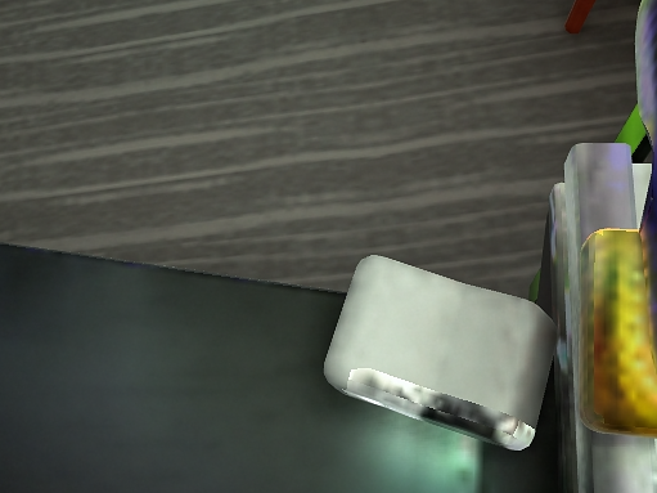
Query: How far is the point at x=525, y=142 from where the picture was taken?
Result: 1019 mm.
Query: How far is the white rounded box @ x=468, y=339 from where the picture was taken?
Result: 139 mm.
Query: How far is the point at x=514, y=330 from where the picture was taken?
Result: 138 mm.
Query: How far is the point at x=472, y=90 from where the picture was taken?
Result: 1059 mm.
Query: How far is the point at x=142, y=1 from where the picture was taken?
Result: 1210 mm.
Query: How far is the point at x=453, y=420 from where the picture was taken?
Result: 136 mm.
Query: The point at x=525, y=142 and the point at x=514, y=330: distance?
Result: 935 mm.
